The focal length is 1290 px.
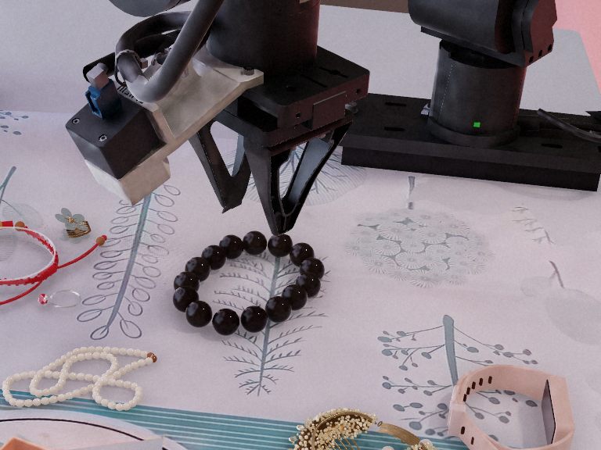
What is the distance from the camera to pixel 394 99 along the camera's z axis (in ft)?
3.109

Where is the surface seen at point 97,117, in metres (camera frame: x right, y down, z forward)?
(-0.096, -0.051, 0.613)

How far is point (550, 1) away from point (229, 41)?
278 millimetres

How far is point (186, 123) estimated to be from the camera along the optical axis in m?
0.628

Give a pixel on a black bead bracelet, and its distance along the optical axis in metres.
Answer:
(277, 309), 0.736 metres

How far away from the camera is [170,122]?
0.632 metres

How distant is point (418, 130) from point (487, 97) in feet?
0.191

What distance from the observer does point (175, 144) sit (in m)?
0.628

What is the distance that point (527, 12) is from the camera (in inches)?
32.28

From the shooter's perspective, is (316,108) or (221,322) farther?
(221,322)

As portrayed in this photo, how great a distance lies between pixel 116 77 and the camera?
2.009 feet

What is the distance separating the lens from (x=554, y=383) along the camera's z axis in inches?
26.75

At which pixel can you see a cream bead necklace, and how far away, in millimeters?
(73, 358), 699 millimeters

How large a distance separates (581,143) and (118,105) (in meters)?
0.412

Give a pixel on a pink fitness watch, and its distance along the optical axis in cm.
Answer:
[476,440], 65.5 cm

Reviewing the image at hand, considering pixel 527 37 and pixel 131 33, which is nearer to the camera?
pixel 131 33

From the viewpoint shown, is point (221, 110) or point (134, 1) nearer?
point (134, 1)

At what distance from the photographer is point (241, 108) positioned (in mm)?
652

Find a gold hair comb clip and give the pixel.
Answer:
[325, 425]

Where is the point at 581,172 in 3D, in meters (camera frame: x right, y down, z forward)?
(0.195, -0.037, 0.900)

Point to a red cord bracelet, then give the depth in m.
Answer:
(48, 269), 0.761 m

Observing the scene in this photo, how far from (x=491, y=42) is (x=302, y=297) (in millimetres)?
217
